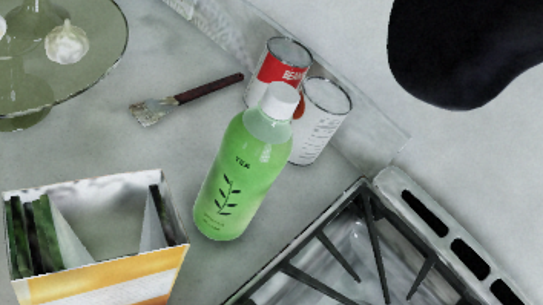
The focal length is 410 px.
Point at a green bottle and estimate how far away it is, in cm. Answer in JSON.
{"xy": [224, 209], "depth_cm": 41.7}
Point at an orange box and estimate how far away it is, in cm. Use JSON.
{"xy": [98, 215], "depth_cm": 34.6}
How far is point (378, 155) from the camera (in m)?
0.593
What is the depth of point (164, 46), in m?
0.645
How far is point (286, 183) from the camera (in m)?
0.561
